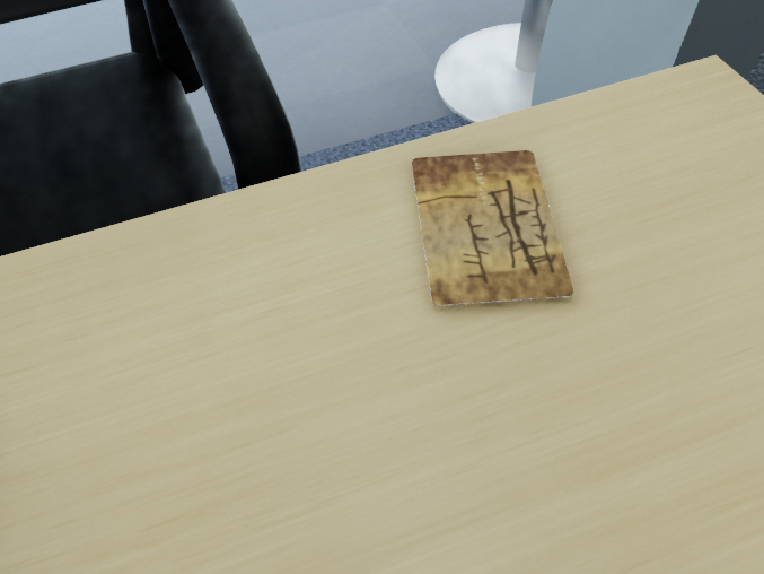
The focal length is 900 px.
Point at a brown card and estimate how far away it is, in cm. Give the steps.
Pixel: (495, 203)
Endpoints: (422, 237), (552, 218)
Span in the image = √((552 − 422)² + (237 − 218)²) = 131 px
True span ≈ 5.4 cm
Distance from the camera = focal length × true span / span in the image = 900 × 5.4 / 131 = 37.1 cm
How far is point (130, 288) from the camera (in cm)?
35.5
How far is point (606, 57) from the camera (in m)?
1.163
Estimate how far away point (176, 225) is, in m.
0.378
